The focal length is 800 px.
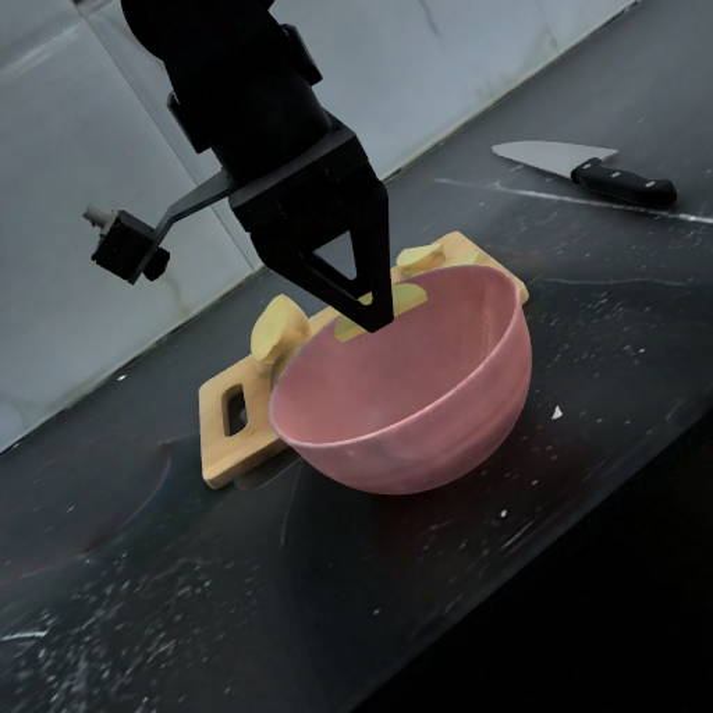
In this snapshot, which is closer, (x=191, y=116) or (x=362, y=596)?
(x=191, y=116)

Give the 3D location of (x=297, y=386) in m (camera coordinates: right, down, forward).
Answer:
(-0.035, 0.018, 0.472)

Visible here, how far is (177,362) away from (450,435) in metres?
0.479

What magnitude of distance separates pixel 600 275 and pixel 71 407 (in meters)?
0.577

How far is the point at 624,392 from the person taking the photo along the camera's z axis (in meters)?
0.420

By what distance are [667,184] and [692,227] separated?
0.135ft

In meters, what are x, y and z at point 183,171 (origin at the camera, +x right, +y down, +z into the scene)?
(-0.181, -0.193, 0.838)

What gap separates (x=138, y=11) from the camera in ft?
1.101

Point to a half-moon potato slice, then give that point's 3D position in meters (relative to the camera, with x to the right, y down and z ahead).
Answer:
[414,297], at (0.030, -0.031, 0.422)

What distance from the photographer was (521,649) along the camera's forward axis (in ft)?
3.964

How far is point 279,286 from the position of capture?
0.828 m

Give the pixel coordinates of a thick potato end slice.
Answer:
(429, 256)

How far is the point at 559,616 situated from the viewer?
1220 mm

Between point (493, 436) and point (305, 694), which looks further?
point (493, 436)

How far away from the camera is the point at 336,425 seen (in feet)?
1.574

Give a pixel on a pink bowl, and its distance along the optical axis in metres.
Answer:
(444,355), 0.494 metres

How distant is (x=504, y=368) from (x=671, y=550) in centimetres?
53.4

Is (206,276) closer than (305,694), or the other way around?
(305,694)

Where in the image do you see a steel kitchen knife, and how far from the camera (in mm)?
[568, 162], 683 mm

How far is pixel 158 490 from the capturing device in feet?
1.965

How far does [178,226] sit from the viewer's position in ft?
2.792
